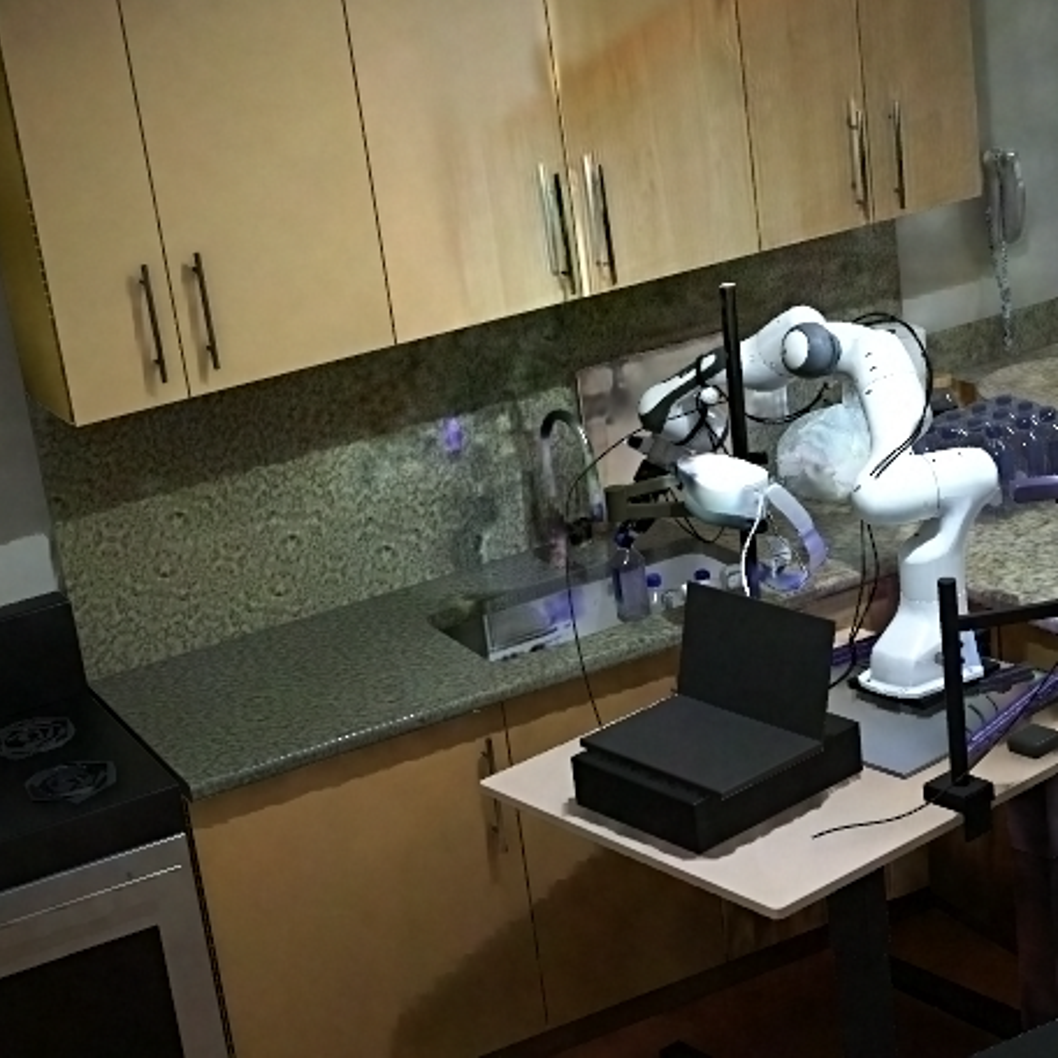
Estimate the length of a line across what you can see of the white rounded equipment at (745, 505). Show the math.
Actual size ≈ 30.2 cm
Edges: (693, 454), (814, 571)
Size in pixels = √((814 − 693)² + (571 − 454)²) = 168 px
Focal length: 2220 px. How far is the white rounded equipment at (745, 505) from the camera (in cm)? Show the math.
Distance from the camera = focal length × actual size ÷ size in pixels = 2220 × 30.2 ÷ 168 = 399.1 cm
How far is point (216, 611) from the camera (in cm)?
447.2
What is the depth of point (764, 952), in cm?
457.9
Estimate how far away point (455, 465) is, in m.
4.612
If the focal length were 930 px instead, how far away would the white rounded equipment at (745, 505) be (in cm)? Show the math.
Distance from the camera = focal length × actual size ÷ size in pixels = 930 × 30.2 ÷ 168 = 167.2 cm
